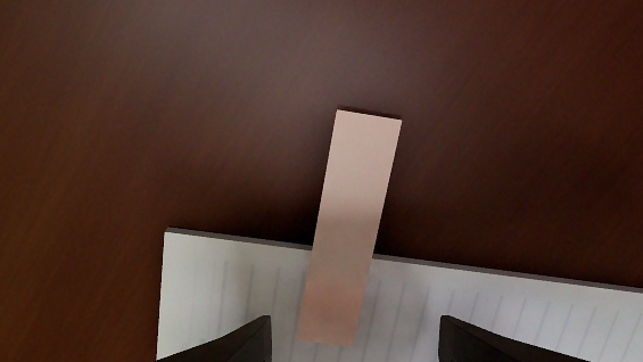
3D distance between the spot at x=601, y=314 and the spot at x=208, y=27: 0.152 m
the spot at x=208, y=27 depth: 0.135 m
greater camera distance (the spot at x=601, y=314, the spot at x=618, y=64): The spot at x=601, y=314
the spot at x=7, y=183 to the spot at x=203, y=331 straight line: 0.074 m
